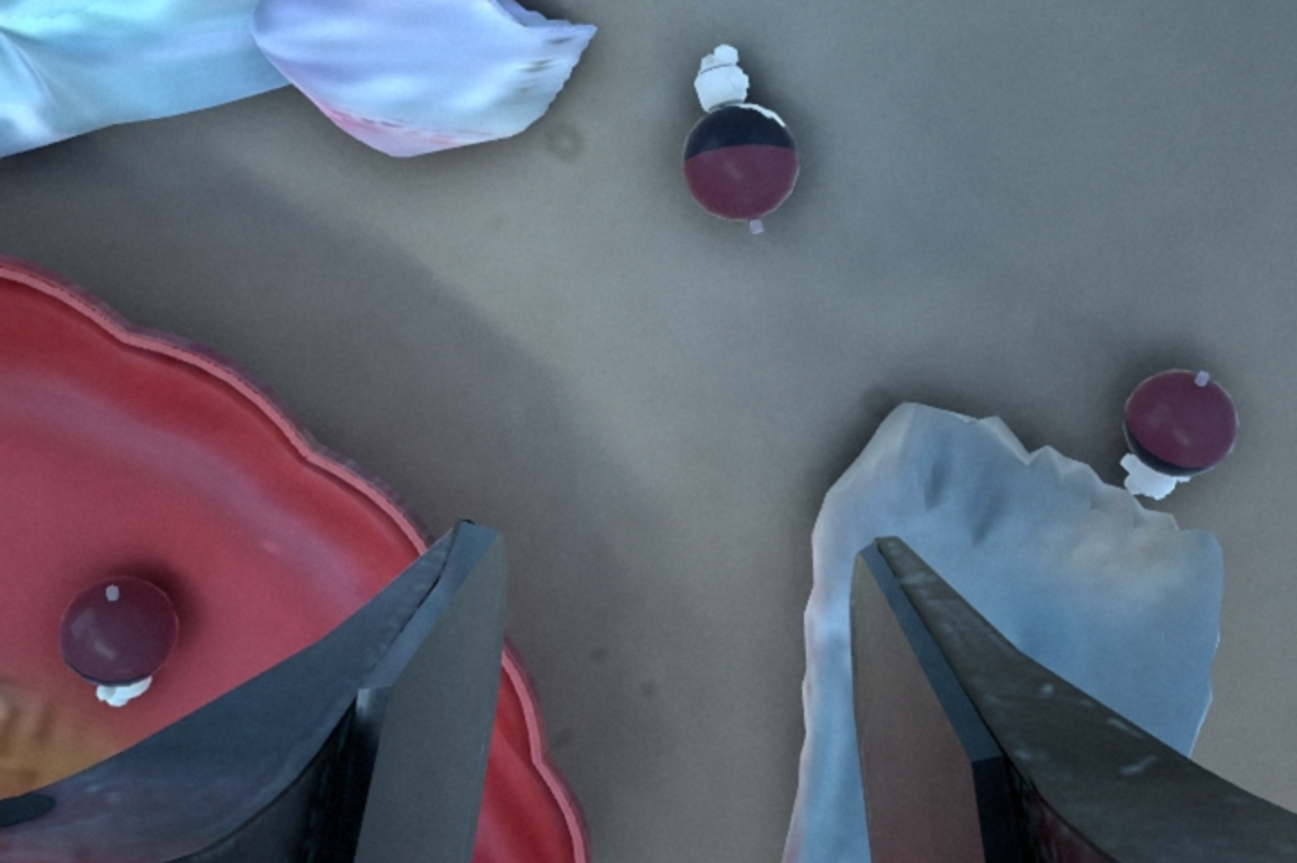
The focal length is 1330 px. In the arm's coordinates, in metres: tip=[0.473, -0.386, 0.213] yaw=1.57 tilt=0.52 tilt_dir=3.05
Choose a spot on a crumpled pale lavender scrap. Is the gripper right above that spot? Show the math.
Crumpled pale lavender scrap: at (434, 8)
Where the gripper would land: (646, 254)
Error right in the image ≈ -0.036 m
Error up in the image ≈ 0.045 m
Image right, in the arm's axes = (cos(yaw), sin(yaw)) = (cos(1.57), sin(1.57)) = (0.001, 1.000)
Image up, in the arm's axes = (-sin(yaw), cos(yaw)) = (-1.000, 0.001)
Move = error right · image right + error up · image up = -0.036 · (0.001, 1.000) + 0.045 · (-1.000, 0.001) = (-0.045, -0.036) m
Target = tip + move = (0.473, -0.386) + (-0.045, -0.036) = (0.428, -0.422) m
Length of the move = √((-0.045)² + (-0.036)²) = 0.058 m
Lined up (within 0.02 m)? 0.058 ≥ 0.02, so no
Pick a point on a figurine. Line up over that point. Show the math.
Figurine: at (725, 151)
Where the gripper would land: (646, 254)
Error right in the image ≈ 0.013 m
Error up in the image ≈ 0.023 m
Image right, in the arm's axes = (cos(yaw), sin(yaw)) = (cos(1.57), sin(1.57)) = (0.001, 1.000)
Image up, in the arm's axes = (-sin(yaw), cos(yaw)) = (-1.000, 0.001)
Move = error right · image right + error up · image up = 0.013 · (0.001, 1.000) + 0.023 · (-1.000, 0.001) = (-0.023, 0.013) m
Target = tip + move = (0.473, -0.386) + (-0.023, 0.013) = (0.450, -0.373) m
Length of the move = √((-0.023)² + 0.013²) = 0.026 m
Already lined up (within 0.02 m)? 0.026 ≥ 0.02, so no
